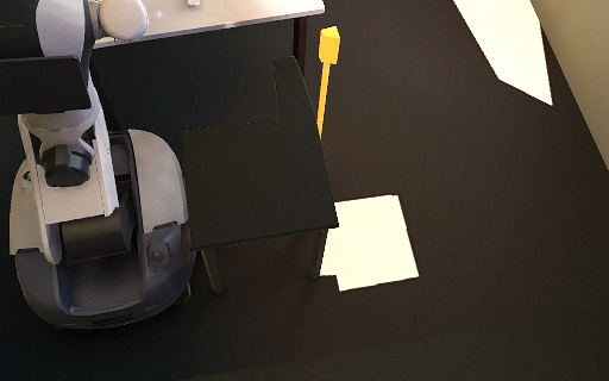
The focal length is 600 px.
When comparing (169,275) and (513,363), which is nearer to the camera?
(169,275)

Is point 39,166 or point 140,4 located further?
point 39,166

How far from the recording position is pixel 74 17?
4.712 feet

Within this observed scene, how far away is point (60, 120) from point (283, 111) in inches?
27.52

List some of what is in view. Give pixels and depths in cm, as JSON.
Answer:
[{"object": "black furniture", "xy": [230, 167], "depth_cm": 189.6}]

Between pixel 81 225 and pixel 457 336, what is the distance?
1.419m

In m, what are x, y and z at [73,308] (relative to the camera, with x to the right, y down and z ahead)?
(-0.764, 0.391, 1.964)

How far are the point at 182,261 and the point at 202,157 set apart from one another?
0.393m

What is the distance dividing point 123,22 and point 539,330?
72.90 inches

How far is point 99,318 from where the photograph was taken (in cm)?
199.7

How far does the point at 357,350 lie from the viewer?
2233mm

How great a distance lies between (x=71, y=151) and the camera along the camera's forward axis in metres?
1.802

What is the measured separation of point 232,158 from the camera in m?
1.910

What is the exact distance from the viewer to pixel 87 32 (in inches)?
58.36

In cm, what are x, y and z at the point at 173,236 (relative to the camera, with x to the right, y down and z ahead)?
(-45.1, 15.7, 204.3)

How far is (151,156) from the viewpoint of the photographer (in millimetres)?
2180

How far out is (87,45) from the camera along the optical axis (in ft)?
4.965
